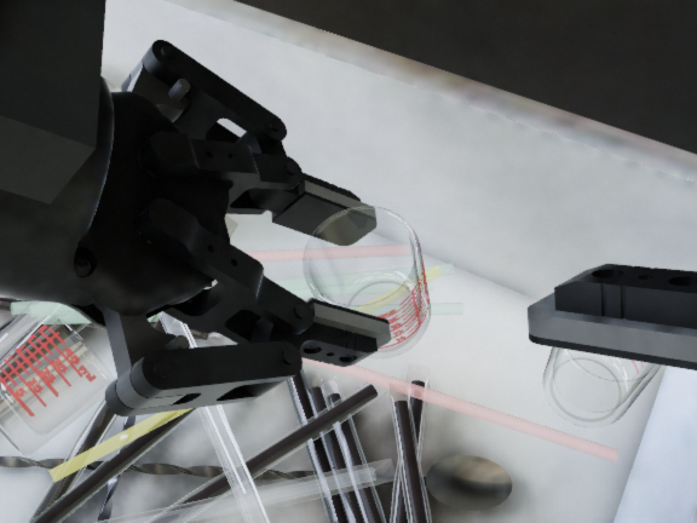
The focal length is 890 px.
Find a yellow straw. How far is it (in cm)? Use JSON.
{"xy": [86, 460], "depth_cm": 38.7}
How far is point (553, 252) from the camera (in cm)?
41.2
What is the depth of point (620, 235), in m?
0.380
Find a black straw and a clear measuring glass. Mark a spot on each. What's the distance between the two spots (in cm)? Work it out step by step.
Black straw: pixel (289, 444), depth ≈ 39.3 cm
Clear measuring glass: pixel (46, 389), depth ≈ 39.0 cm
Difference in the image plane ≈ 10.9 cm
Depth difference = 39.3 − 39.0 = 0.3 cm
Distance = √(difference in the image plane² + depth difference²) = √(10.9² + 0.3²) = 10.9 cm
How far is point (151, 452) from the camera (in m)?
0.413
